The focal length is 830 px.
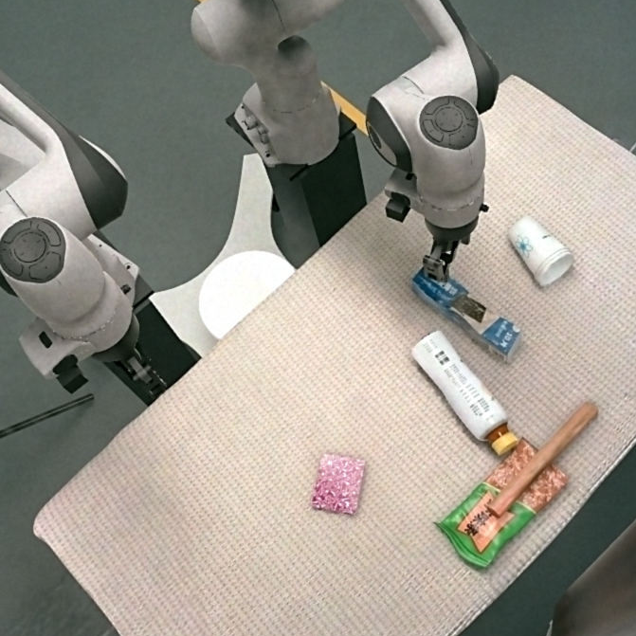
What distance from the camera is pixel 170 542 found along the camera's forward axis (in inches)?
52.09

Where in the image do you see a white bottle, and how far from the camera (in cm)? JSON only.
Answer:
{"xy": [464, 392], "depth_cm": 129.6}

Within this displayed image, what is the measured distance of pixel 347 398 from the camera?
138.2 centimetres

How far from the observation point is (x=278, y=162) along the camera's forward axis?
158.2 cm

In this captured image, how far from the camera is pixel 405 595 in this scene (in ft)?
4.060

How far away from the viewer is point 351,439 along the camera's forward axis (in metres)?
1.352

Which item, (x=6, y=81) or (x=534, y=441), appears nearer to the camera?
(x=6, y=81)

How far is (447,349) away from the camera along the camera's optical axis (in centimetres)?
133.5

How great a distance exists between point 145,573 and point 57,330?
0.549m

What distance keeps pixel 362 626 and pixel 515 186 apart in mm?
794

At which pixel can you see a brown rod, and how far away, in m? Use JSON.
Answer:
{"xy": [588, 413], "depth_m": 1.289}

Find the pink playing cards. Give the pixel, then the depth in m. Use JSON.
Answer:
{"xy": [350, 472], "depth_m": 1.320}

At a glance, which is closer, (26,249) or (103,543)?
(26,249)

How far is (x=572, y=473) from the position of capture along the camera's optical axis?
1277 mm

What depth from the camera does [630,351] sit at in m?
1.341

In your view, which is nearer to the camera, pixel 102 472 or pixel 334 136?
pixel 102 472

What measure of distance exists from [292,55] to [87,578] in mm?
911

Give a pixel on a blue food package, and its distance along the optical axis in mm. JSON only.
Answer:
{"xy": [463, 303], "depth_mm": 1367}

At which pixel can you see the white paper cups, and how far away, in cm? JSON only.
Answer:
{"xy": [550, 264], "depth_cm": 135.9}

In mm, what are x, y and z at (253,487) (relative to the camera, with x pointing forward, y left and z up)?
(1341, 104, -273)

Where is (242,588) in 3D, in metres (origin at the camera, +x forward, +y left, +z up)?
(1.279, 0.116, -0.414)

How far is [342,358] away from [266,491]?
254 millimetres
